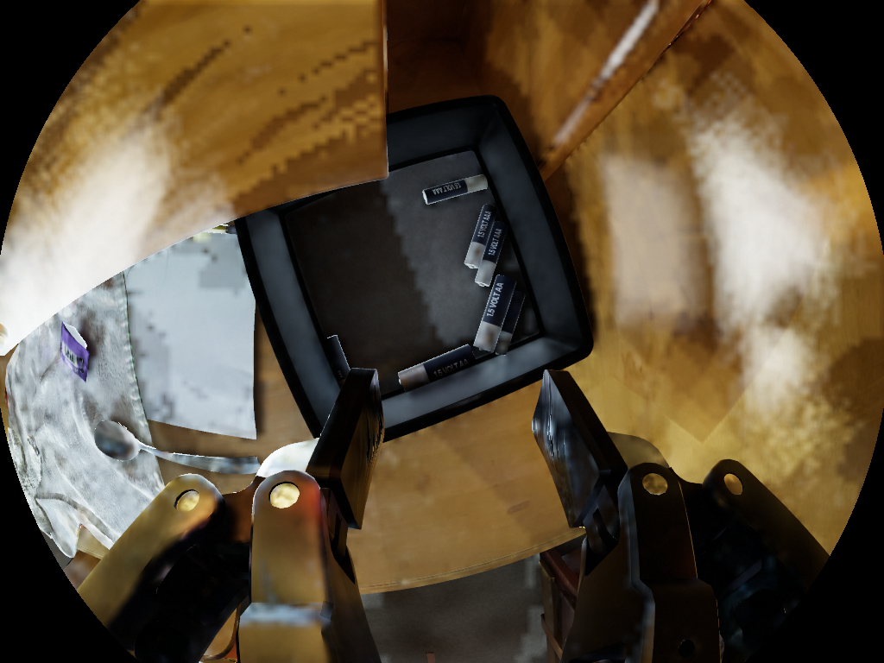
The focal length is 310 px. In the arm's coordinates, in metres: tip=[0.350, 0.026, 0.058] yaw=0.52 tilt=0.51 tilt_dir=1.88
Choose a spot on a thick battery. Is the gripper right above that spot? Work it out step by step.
Thick battery: at (501, 298)
Going straight down, the gripper lands at: (431, 367)
Gap right in the picture ≈ 0.045 m
Gap up in the picture ≈ 0.044 m
Picture right, in the arm's axes = (cos(yaw), sin(yaw)) = (cos(0.52), sin(0.52)) = (0.868, 0.497)
Picture up, in the arm's axes = (-sin(yaw), cos(yaw)) = (-0.497, 0.868)
Move = gap right × picture right + gap up × picture up = 0.045 × (0.868, 0.497) + 0.044 × (-0.497, 0.868) = (0.017, 0.061) m
Goal = tip + move = (0.350, 0.026) + (0.017, 0.061) = (0.367, 0.087) m
Length of the move = √(0.017² + 0.061²) = 0.063 m
Lined up (within 0.02 m)? 0.063 ≥ 0.02, so no
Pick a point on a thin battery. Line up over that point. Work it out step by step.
Thin battery: at (334, 357)
Going straight down, the gripper lands at: (431, 367)
Gap right in the picture ≈ -0.062 m
Gap up in the picture ≈ 0.005 m
Picture right, in the arm's axes = (cos(yaw), sin(yaw)) = (cos(0.52), sin(0.52)) = (0.868, 0.497)
Picture up, in the arm's axes = (-sin(yaw), cos(yaw)) = (-0.497, 0.868)
Move = gap right × picture right + gap up × picture up = -0.062 × (0.868, 0.497) + 0.005 × (-0.497, 0.868) = (-0.056, -0.026) m
Goal = tip + move = (0.350, 0.026) + (-0.056, -0.026) = (0.294, 0.000) m
Length of the move = √((-0.056)² + (-0.026)²) = 0.062 m
Lined up already (within 0.02 m)? 0.062 ≥ 0.02, so no
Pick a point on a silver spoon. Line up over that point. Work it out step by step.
Silver spoon: at (115, 441)
Going straight down, the gripper lands at: (431, 367)
Gap right in the picture ≈ -0.314 m
Gap up in the picture ≈ -0.088 m
Picture right, in the arm's axes = (cos(yaw), sin(yaw)) = (cos(0.52), sin(0.52)) = (0.868, 0.497)
Picture up, in the arm's axes = (-sin(yaw), cos(yaw)) = (-0.497, 0.868)
Move = gap right × picture right + gap up × picture up = -0.314 × (0.868, 0.497) + (-0.088) × (-0.497, 0.868) = (-0.229, -0.232) m
Goal = tip + move = (0.350, 0.026) + (-0.229, -0.232) = (0.121, -0.206) m
Length of the move = √((-0.229)² + (-0.232)²) = 0.326 m
Lined up already (within 0.02 m)? 0.326 ≥ 0.02, so no
